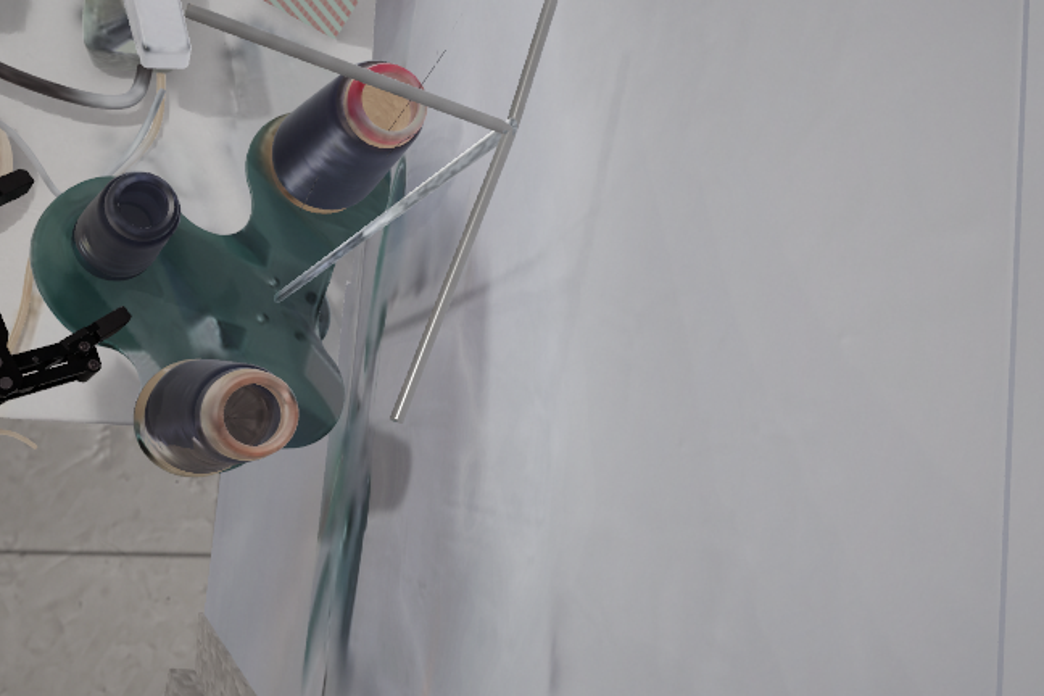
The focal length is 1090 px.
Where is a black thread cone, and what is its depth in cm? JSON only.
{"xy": [129, 245], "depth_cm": 54.9}
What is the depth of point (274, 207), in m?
0.701
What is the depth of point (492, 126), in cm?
31.8
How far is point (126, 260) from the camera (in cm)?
58.8
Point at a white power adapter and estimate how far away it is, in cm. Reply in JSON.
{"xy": [168, 42], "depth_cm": 68.4}
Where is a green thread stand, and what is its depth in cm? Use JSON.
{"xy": [284, 277], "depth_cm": 70.0}
